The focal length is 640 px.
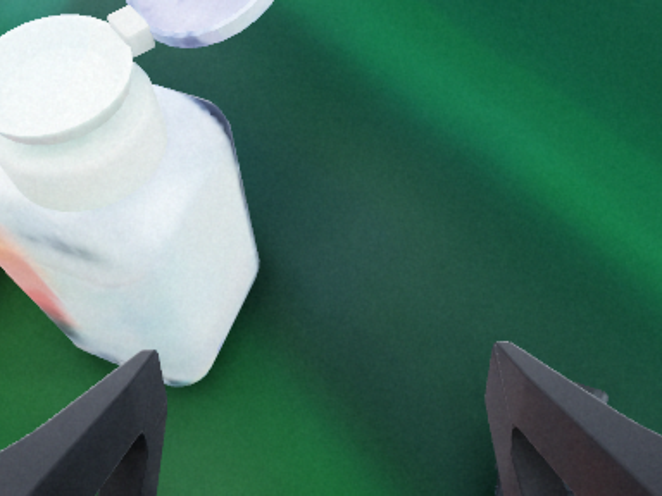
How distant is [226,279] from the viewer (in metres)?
0.21

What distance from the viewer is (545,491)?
9.9cm

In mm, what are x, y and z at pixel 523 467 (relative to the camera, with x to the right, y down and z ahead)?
(30, 34, 102)

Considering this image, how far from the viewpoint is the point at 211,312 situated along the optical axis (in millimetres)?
202

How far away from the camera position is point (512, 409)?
10.2 cm

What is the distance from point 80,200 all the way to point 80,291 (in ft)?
0.09

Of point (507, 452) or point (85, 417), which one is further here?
point (507, 452)

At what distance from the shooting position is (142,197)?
0.15m

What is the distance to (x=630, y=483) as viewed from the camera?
0.07 metres

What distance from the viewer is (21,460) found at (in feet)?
0.23

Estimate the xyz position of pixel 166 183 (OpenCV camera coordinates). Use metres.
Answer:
(-0.041, -0.016, 0.157)

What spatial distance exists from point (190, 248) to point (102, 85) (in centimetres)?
4.9

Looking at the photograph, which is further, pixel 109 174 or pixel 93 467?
pixel 109 174

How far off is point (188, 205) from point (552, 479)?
0.10m

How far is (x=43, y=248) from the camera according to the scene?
150mm

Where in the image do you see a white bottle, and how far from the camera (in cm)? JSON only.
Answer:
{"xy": [124, 262], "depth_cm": 14.8}

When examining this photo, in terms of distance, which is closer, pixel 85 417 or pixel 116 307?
pixel 85 417

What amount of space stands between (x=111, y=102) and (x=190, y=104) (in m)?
0.04
